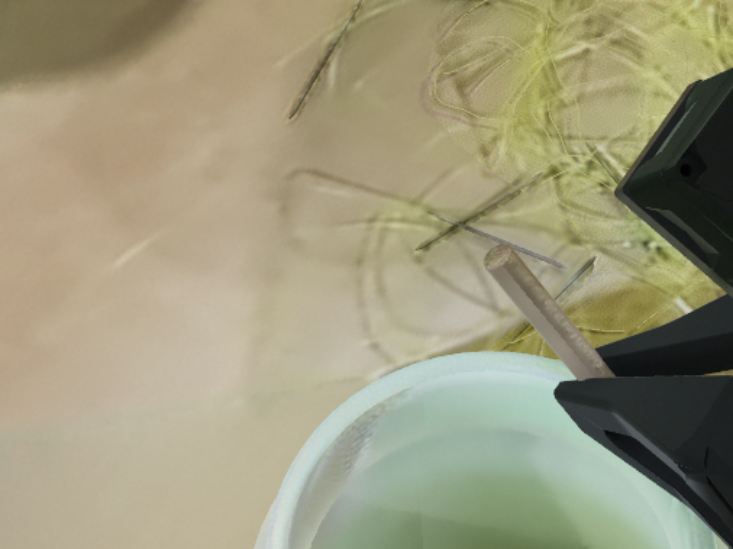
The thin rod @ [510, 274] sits 487 millimetres from the camera.
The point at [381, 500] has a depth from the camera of 618 millimetres.
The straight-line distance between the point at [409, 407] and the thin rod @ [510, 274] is 87 millimetres.
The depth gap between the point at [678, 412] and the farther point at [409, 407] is 109 millimetres.
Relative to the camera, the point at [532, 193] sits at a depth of 735 millimetres.
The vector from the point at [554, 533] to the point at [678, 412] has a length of 192 millimetres.
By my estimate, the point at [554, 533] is 644 millimetres from the camera.
